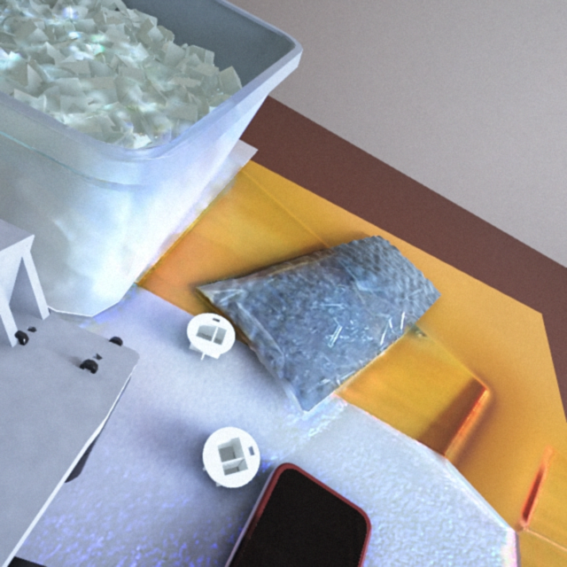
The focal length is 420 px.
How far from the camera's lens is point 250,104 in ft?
0.888

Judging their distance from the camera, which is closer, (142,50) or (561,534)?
(561,534)

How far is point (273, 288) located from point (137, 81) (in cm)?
17.9

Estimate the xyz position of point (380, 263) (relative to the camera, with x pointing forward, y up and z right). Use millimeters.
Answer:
(397, 19, 92)

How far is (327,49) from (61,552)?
5.933 feet

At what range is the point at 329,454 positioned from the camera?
0.890 feet

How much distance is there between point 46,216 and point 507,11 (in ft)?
5.529

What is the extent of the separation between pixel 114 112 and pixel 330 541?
27.0cm

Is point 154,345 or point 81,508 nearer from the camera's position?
point 81,508

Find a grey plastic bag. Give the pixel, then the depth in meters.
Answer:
(344, 286), 0.351 meters

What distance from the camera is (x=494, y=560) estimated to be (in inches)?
10.42

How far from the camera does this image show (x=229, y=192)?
424mm

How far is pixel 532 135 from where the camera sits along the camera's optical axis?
1547 mm

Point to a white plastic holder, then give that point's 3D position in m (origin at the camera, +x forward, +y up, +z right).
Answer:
(223,335), at (0.292, -0.036, -0.042)

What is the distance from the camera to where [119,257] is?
23.6cm

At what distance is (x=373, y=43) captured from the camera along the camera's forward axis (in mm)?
1570

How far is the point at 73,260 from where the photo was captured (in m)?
0.227

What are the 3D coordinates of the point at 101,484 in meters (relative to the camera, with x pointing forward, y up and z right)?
(0.214, -0.103, -0.094)
